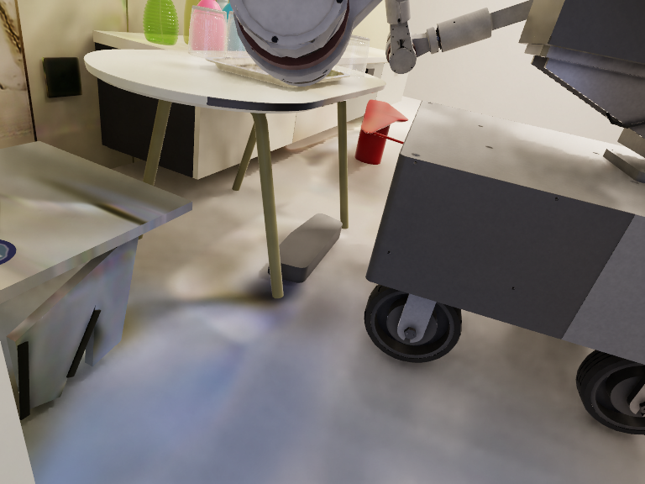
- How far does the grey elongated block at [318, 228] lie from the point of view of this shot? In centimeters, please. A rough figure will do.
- Approx. 108 cm
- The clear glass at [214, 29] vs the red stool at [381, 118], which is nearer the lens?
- The clear glass
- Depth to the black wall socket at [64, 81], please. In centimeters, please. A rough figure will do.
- Approx. 104 cm
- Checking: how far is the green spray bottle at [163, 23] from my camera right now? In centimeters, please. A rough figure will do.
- Approx. 103 cm
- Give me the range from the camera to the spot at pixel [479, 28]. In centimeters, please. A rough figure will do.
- Approx. 96 cm
